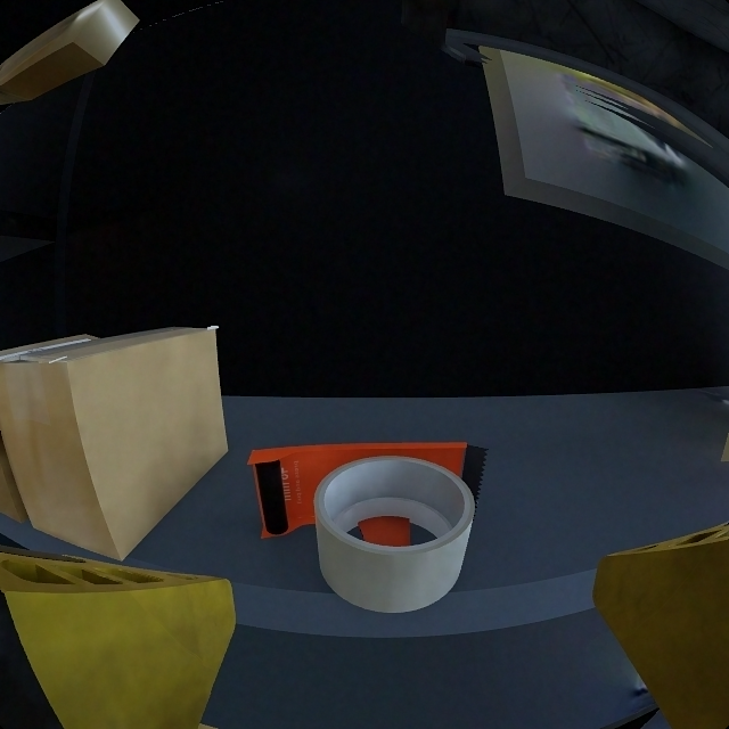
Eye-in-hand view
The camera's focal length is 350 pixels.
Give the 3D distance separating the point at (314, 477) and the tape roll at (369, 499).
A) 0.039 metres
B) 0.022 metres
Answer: A
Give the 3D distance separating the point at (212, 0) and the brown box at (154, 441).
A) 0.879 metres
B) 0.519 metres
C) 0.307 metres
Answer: A
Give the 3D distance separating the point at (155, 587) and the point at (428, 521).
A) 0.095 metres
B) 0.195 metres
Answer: B
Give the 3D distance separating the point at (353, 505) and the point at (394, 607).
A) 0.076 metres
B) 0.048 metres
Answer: A
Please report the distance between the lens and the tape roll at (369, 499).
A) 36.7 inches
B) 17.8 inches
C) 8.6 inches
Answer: C
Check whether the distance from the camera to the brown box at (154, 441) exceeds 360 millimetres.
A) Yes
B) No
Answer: B
